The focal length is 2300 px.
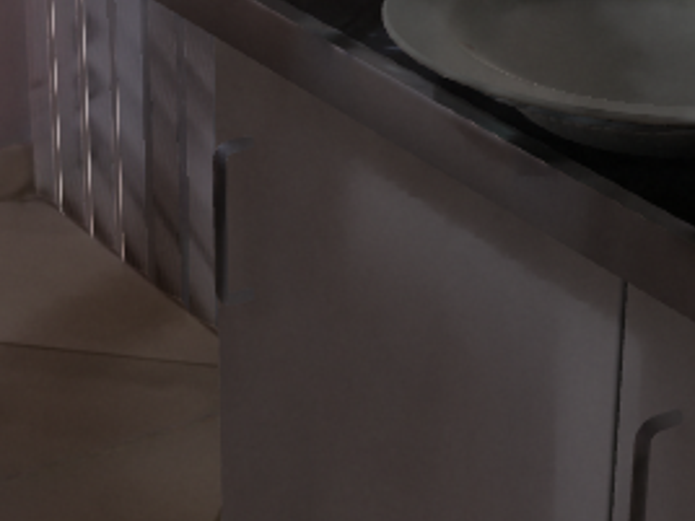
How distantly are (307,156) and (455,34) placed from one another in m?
0.232

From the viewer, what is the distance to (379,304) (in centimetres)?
128.2

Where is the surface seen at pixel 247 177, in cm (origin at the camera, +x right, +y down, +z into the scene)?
(-5.9, -5.0, 137.9)

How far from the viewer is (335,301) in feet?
4.343

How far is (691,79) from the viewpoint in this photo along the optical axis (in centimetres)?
107.7

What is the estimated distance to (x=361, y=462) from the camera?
1342 mm

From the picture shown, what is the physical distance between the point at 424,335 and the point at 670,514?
20.7cm

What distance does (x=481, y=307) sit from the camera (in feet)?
3.919

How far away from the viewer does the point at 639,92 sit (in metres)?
1.058

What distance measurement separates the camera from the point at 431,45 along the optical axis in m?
1.069

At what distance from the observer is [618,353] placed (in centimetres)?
110.3

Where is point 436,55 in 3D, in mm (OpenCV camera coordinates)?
(41, -94, 1052)

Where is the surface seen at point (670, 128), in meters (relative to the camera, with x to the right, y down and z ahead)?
(0.143, -0.058, 1.010)

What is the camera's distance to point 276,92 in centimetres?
132.6
